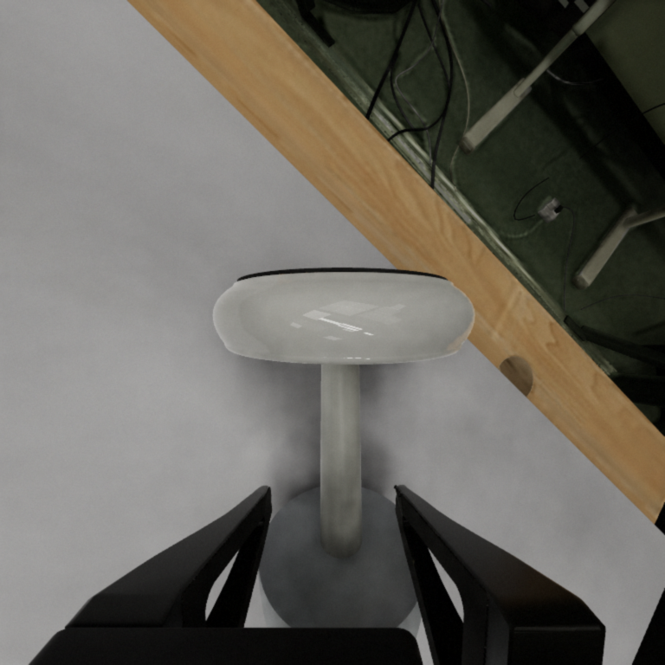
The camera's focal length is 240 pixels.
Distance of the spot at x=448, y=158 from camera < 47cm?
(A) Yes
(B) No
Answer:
B
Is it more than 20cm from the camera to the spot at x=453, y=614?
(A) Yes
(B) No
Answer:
B
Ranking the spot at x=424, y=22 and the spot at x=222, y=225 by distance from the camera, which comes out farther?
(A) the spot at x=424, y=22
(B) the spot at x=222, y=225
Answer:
A
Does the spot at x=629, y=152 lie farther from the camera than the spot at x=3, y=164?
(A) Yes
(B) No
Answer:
A
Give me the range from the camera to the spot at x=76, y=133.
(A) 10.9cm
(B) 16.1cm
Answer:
B
